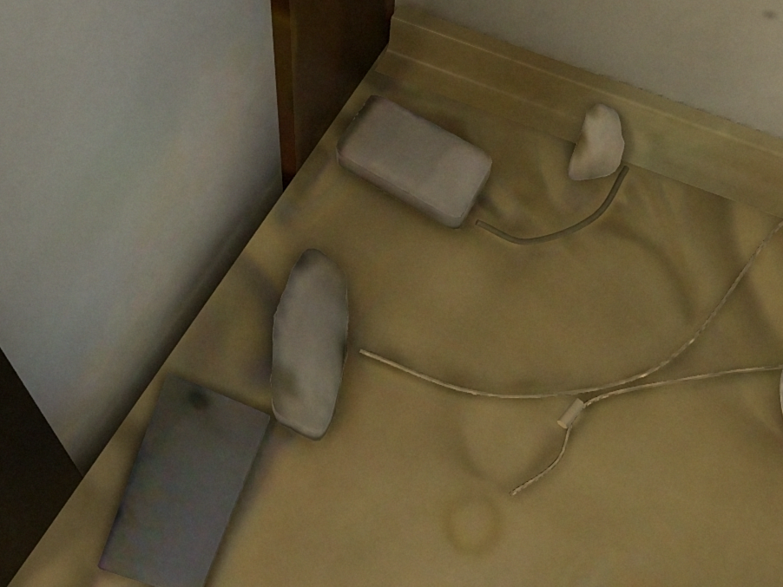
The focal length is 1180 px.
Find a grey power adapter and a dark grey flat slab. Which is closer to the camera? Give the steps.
Grey power adapter: pixel (406, 163), depth ~ 99.4 cm
Dark grey flat slab: pixel (172, 492), depth ~ 87.5 cm
Depths: 87.5 < 99.4
Closer: dark grey flat slab
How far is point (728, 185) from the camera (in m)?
1.029
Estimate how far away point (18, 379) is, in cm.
69.9
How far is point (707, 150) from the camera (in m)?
1.021
